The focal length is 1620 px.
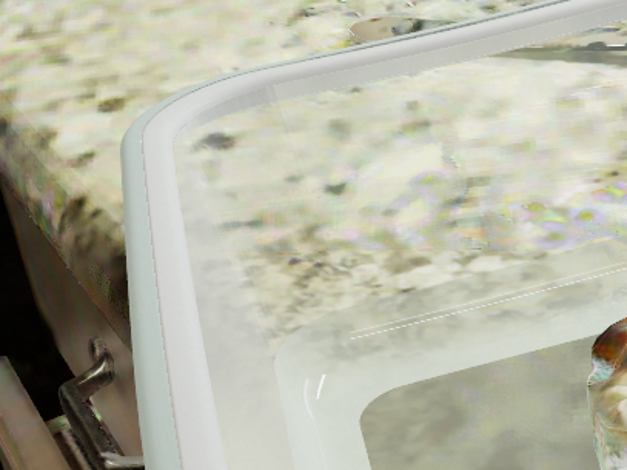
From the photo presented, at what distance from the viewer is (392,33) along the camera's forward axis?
48.5 cm

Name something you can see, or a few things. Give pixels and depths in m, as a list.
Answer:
- clear container (422, 275): 0.310 m

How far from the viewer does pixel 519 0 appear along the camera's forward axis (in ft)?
1.647

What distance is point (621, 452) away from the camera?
24.7 centimetres

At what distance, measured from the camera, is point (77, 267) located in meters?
0.419
